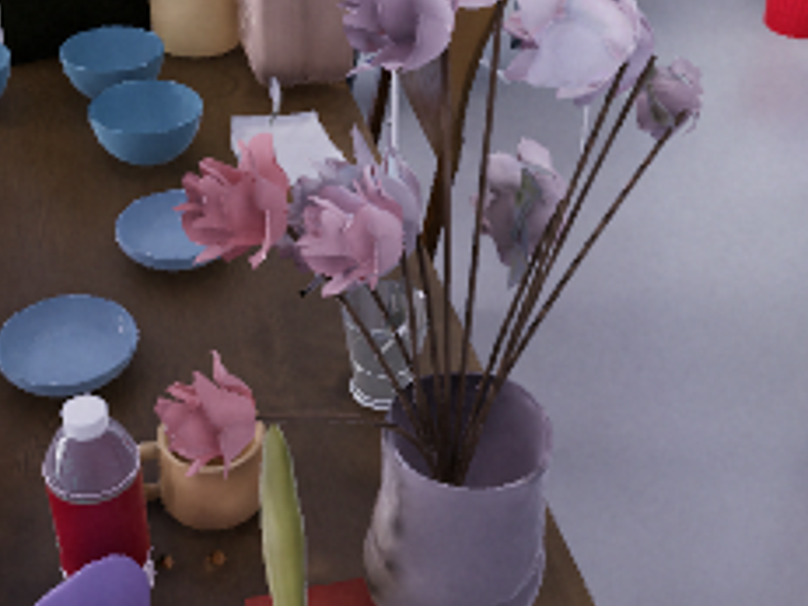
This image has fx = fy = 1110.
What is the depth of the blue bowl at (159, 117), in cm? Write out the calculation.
Actual span ≈ 13.2 cm
Edges: (90, 122), (199, 122)
Apparent span = 199 - 90 = 109 px
Depth = focal length * actual span / apparent span = 1110 * 13.2 / 109 = 134.4 cm
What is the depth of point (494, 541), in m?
0.73
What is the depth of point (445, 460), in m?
0.79
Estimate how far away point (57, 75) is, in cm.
161.9
